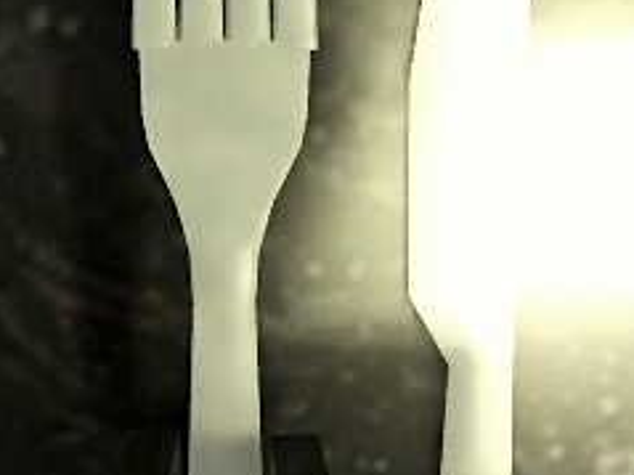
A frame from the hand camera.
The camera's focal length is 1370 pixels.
How far is the disposable knife near (486, 17) from me, looking through this camera?
A: 0.188 meters
B: 0.117 meters
C: 0.072 meters
A

Estimate the distance between the camera and the surface at (569, 54).
A: 0.308 meters
B: 0.493 meters
C: 0.192 meters
D: 0.788 meters
C

how far away is the disposable fork near (250, 136) from the camera in this shot
A: 0.303 meters
B: 0.174 meters
C: 0.525 meters
B

What's the depth of the surface at (439, 317) in this frame?
A: 0.334 meters
B: 0.576 meters
C: 0.193 meters
C

distance from camera to the surface at (96, 9)?
A: 0.271 meters
B: 0.187 meters
B

